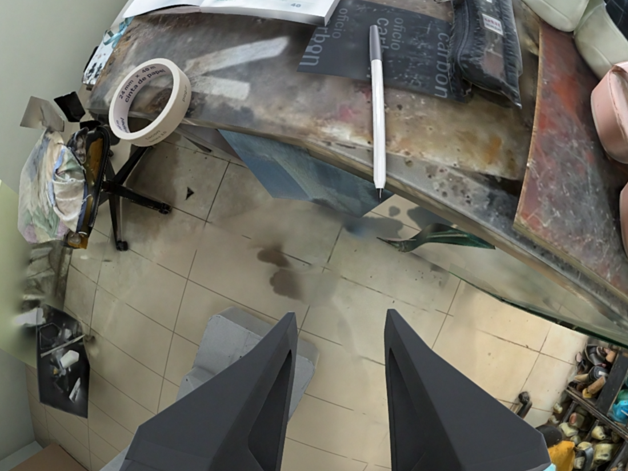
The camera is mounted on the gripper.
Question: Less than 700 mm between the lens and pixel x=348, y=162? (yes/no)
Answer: yes

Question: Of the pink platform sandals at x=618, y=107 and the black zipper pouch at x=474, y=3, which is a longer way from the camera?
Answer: Looks like the black zipper pouch.

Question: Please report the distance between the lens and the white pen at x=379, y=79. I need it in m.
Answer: It's about 0.238 m away.

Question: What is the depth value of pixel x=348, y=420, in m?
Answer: 1.325 m.

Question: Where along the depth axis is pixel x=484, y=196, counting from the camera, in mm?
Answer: Pixel x=484, y=196 sits about 234 mm away.

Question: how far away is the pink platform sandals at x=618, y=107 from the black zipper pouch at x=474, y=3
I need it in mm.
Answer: I'd say 174 mm.

